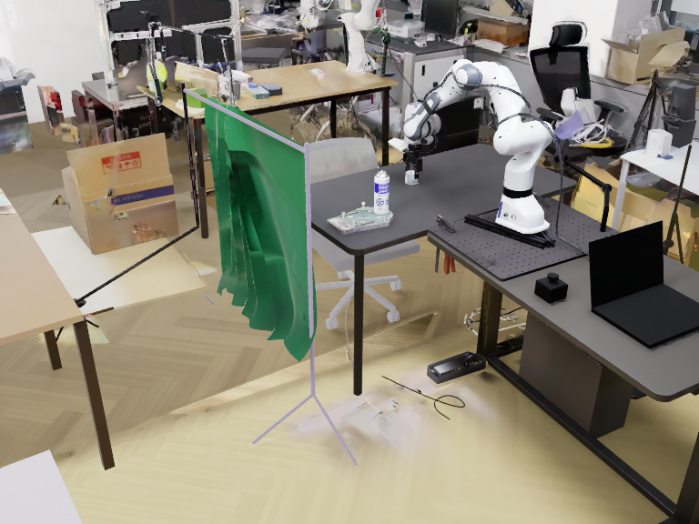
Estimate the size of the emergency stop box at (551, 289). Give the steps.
Real size ~ 9.8 cm
Opposite edges: (540, 278), (561, 299)
Size in pixels = sqrt((561 - 540)**2 + (299 - 278)**2) = 30 px
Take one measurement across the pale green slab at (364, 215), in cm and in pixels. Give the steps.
Real size ~ 29.0 cm
Opposite edges: (326, 223), (391, 211)
Size in pixels = sqrt((391 - 326)**2 + (223 - 211)**2) = 66 px
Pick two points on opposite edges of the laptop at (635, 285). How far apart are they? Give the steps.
Real size ~ 39.4 cm
Opposite edges: (615, 233), (659, 344)
Size in pixels = sqrt((659 - 615)**2 + (344 - 233)**2) = 119 px
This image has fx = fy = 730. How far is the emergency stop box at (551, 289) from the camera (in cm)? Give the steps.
Depth = focal length * real size / size in pixels = 730 * 9.8 / 30 = 238.5 cm
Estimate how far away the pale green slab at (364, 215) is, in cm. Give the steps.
Depth = focal length * real size / size in pixels = 730 * 29.0 / 66 = 320.8 cm
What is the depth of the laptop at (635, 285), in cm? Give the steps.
Depth = focal length * real size / size in pixels = 730 * 39.4 / 119 = 241.7 cm
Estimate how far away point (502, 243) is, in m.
2.865
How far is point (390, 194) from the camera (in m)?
3.336
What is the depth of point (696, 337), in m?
2.318
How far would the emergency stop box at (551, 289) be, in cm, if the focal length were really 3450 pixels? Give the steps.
Depth = focal length * real size / size in pixels = 3450 * 9.8 / 30 = 1127.0 cm
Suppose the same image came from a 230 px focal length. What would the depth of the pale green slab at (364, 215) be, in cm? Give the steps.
Depth = focal length * real size / size in pixels = 230 * 29.0 / 66 = 101.1 cm
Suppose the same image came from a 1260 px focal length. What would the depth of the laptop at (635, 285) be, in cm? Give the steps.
Depth = focal length * real size / size in pixels = 1260 * 39.4 / 119 = 417.2 cm
